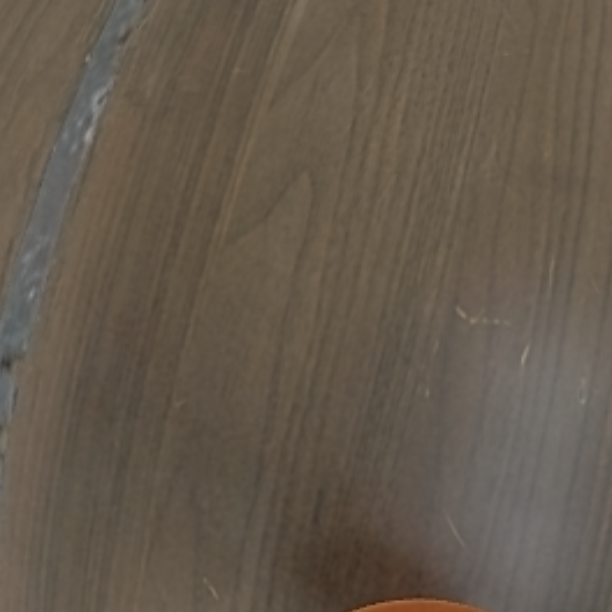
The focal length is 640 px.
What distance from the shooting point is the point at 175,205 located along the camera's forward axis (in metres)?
0.235

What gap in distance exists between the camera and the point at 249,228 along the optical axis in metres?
0.229

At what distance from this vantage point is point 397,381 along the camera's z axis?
0.693 ft

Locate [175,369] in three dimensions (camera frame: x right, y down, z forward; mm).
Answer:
(-47, 22, 224)

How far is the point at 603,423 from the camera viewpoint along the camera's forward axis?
0.649 feet

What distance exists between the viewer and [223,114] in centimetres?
23.9

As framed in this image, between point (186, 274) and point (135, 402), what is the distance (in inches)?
1.94

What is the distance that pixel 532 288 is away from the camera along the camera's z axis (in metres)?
0.210

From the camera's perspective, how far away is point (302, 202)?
0.228m

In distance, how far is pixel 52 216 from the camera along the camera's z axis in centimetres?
24.4

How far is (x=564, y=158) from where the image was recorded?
216 mm

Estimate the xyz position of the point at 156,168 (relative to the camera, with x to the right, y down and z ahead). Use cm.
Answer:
(-5.8, -5.4, 24.0)

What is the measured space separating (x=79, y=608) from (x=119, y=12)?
246 mm

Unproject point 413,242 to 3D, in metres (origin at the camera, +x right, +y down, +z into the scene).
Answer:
(0.037, -0.022, 0.219)
